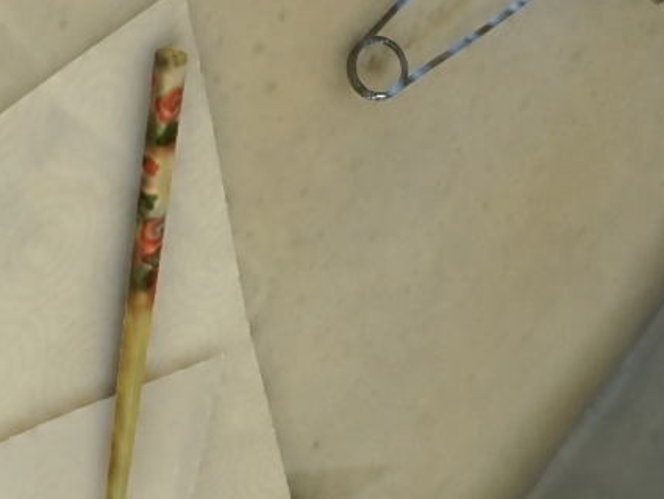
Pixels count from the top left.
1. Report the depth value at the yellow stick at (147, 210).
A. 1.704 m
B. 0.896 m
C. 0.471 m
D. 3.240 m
C
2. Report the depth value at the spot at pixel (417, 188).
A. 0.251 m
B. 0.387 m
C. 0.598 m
C
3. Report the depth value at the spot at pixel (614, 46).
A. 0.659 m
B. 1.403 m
A
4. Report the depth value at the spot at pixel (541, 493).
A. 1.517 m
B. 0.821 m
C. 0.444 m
B
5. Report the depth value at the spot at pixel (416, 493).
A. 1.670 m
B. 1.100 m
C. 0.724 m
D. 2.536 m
C
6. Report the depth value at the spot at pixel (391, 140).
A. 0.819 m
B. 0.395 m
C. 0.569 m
C
